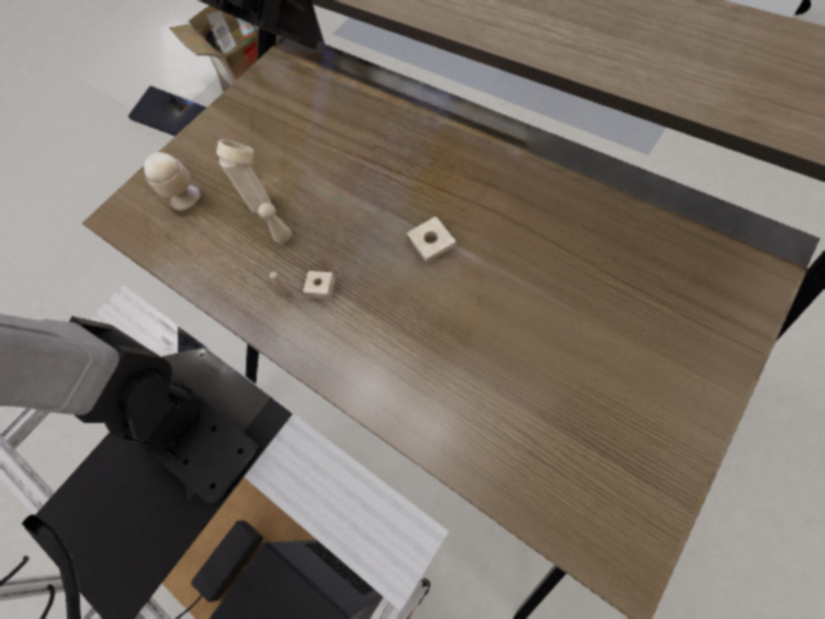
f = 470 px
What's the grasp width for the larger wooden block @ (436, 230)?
About 43 mm.

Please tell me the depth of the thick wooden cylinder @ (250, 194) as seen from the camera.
About 588 mm.

